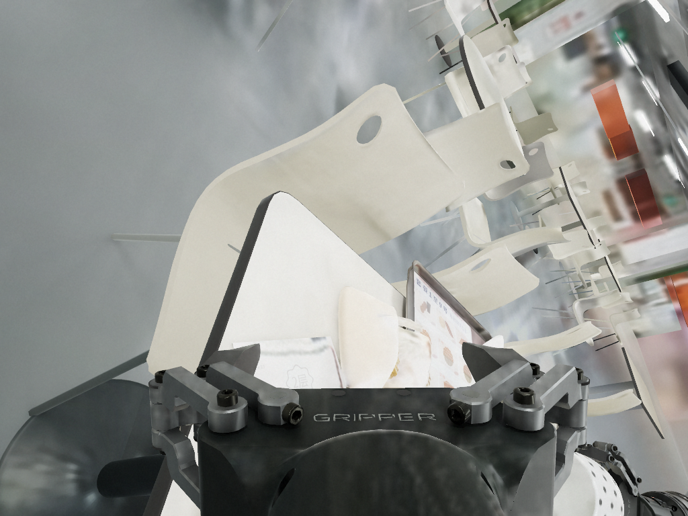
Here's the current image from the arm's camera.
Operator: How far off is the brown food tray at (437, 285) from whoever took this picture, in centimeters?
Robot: 94.0 cm.
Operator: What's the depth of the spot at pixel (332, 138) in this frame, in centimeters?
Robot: 84.6 cm.
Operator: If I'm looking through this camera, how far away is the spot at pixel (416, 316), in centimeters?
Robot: 83.9 cm.
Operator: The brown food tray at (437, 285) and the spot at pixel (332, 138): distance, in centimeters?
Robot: 37.6 cm.
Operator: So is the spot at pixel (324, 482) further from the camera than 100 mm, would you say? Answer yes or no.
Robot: No.
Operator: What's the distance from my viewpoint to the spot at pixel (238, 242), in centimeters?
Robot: 99.0 cm.
